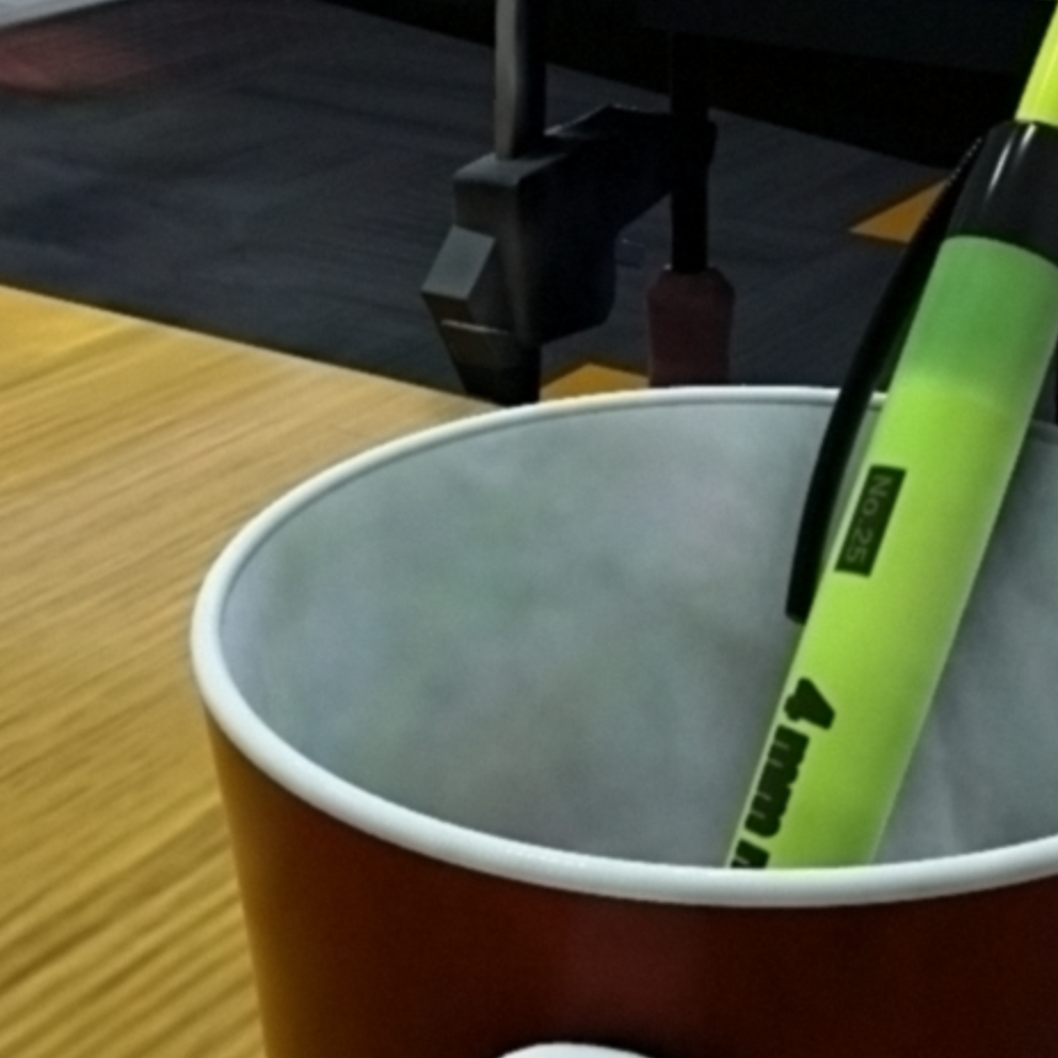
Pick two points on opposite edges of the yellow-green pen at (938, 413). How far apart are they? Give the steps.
Physical span ≈ 1.8 cm
Edges: (843, 381), (1021, 442)
Span in pixels = √((1021 − 843)² + (442 − 381)²) = 188 px
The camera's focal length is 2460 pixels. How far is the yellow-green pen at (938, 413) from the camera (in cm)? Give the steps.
Distance = focal length × physical span ÷ span in pixels = 2460 × 1.8 ÷ 188 = 23.6 cm
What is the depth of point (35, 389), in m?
0.511
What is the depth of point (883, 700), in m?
0.216
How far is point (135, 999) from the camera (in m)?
0.305
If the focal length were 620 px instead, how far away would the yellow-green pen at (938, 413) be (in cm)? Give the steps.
Distance = focal length × physical span ÷ span in pixels = 620 × 1.8 ÷ 188 = 5.9 cm
